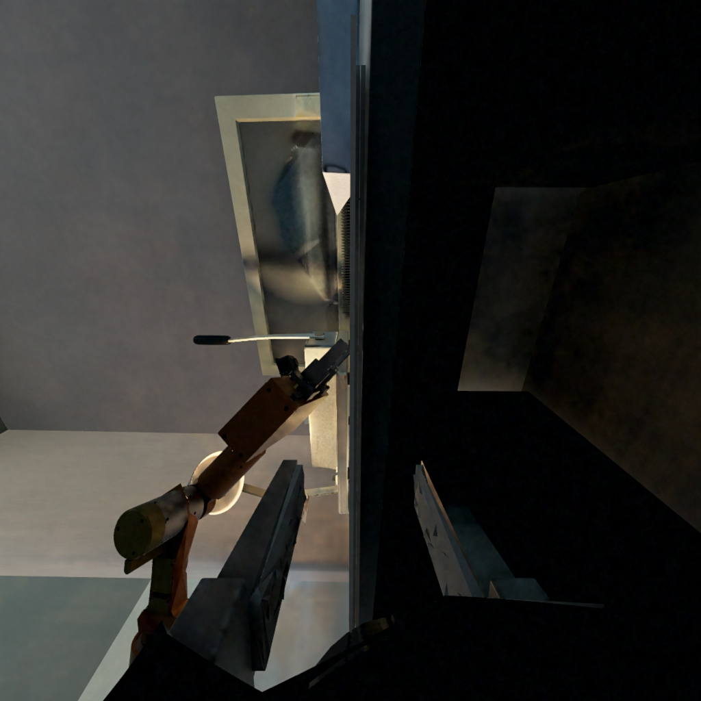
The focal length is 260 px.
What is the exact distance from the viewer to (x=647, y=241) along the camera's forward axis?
67.4 cm

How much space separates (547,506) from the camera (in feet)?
2.056

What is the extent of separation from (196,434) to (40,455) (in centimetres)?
62.4

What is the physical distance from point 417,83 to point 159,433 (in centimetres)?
161.2

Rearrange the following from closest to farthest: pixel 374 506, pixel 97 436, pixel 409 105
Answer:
pixel 409 105 < pixel 374 506 < pixel 97 436

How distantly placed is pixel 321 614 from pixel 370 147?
3.393 feet

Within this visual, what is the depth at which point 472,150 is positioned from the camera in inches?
20.46

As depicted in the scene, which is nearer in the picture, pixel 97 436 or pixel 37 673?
pixel 37 673

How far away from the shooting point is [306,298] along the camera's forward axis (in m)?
0.684

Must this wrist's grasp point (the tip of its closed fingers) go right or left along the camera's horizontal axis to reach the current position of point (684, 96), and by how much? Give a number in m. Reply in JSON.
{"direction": "right", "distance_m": 0.430}

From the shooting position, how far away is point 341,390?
0.461 m

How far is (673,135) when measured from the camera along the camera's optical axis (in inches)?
17.46

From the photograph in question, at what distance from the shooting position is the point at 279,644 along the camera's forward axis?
66.3 cm

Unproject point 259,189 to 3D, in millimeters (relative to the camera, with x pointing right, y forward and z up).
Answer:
(-207, 581, 366)

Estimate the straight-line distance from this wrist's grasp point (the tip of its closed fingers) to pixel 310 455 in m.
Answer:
1.174

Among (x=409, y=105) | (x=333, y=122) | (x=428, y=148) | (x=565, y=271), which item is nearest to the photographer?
(x=409, y=105)

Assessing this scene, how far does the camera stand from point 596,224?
0.816m

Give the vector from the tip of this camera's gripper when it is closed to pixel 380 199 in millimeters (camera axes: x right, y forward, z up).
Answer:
(10, 25, 105)

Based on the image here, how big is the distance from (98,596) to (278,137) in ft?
4.337

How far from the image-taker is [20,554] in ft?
2.533

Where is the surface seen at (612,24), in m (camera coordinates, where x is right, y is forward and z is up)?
(0.230, 0.224, 0.286)

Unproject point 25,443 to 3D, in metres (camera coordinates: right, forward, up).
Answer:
(-1.514, 1.189, -0.436)

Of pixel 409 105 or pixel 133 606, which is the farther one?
pixel 133 606

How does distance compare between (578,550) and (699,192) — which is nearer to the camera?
(578,550)

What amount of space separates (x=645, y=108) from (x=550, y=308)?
2.509 feet

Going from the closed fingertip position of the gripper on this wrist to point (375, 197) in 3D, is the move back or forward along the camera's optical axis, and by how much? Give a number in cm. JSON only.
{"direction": "forward", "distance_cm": 2.4}

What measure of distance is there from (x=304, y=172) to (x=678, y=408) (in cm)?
103.3
